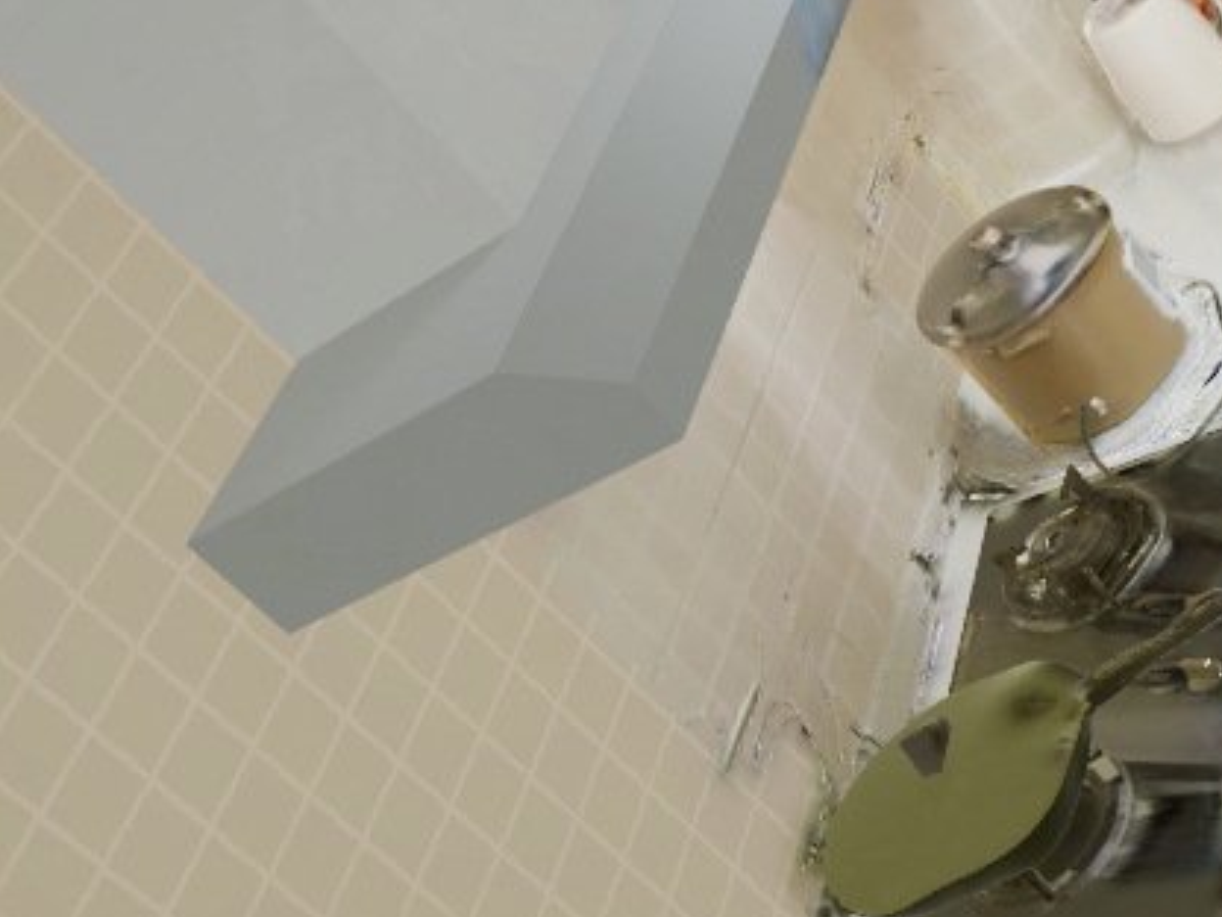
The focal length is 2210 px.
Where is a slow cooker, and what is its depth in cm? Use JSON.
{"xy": [1014, 277], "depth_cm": 286.7}
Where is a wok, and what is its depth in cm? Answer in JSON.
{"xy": [920, 830], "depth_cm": 234.0}
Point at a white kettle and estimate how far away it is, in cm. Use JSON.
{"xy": [1205, 77], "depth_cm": 324.4}
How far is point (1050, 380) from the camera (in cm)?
288.8
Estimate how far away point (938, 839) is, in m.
2.306
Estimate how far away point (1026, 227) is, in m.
2.929
